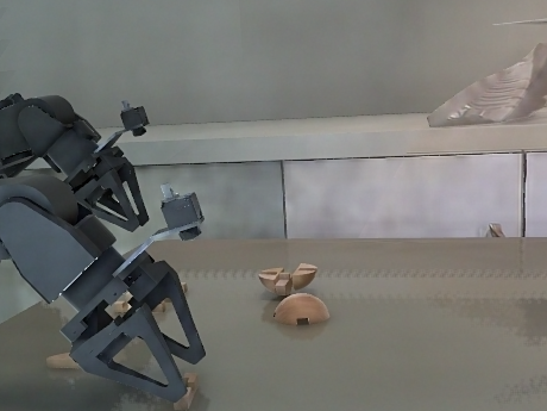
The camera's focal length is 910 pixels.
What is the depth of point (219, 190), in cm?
151.6
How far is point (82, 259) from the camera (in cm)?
68.8
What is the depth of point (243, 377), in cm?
78.6
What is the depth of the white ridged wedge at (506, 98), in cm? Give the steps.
True size ≈ 8.1 cm
Opposite edges: (492, 75), (519, 119)
Size in pixels = √((519 − 492)² + (119 − 75)²) = 52 px
Distance = focal length × true size / size in pixels = 910 × 8.1 / 52 = 141.8 cm
